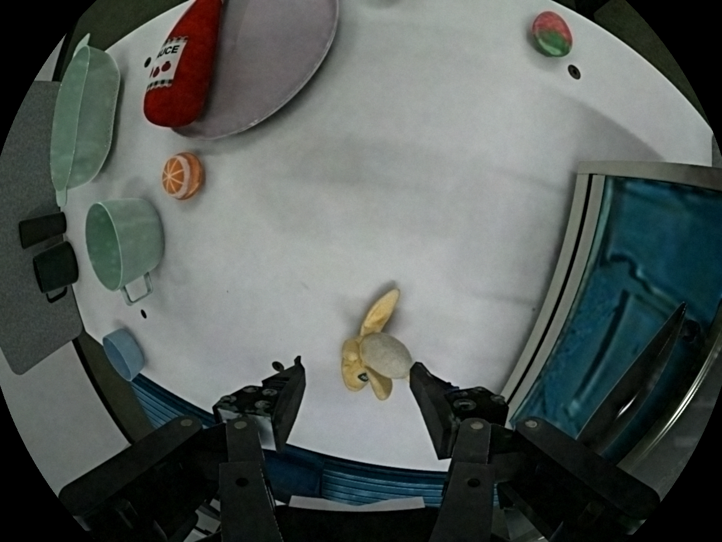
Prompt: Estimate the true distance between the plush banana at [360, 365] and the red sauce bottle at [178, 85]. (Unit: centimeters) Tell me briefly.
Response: roughly 35.4 centimetres

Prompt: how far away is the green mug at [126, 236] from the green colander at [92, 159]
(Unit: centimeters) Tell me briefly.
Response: approx 19.0 centimetres

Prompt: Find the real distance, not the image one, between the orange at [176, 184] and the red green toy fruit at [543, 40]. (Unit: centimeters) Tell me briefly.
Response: I get 42.7 centimetres.

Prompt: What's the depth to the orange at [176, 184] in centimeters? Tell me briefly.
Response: That's 23.6 centimetres.

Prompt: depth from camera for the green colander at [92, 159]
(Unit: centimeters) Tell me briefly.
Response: Roughly 22.8 centimetres.

